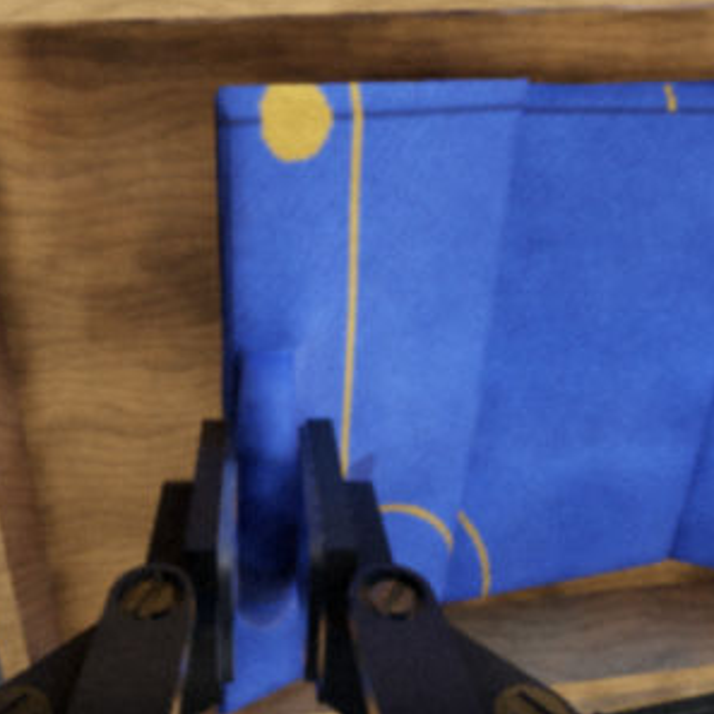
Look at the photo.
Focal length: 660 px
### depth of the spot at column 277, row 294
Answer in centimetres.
12.7 centimetres

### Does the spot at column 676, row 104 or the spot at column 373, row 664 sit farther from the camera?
The spot at column 676, row 104

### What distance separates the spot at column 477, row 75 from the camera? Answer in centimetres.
17.6 centimetres

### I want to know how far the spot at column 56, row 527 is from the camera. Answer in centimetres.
20.3 centimetres

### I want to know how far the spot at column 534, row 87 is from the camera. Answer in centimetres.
16.0 centimetres

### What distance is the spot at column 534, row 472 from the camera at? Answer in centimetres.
21.2 centimetres

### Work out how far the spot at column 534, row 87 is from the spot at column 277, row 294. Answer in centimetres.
8.4 centimetres

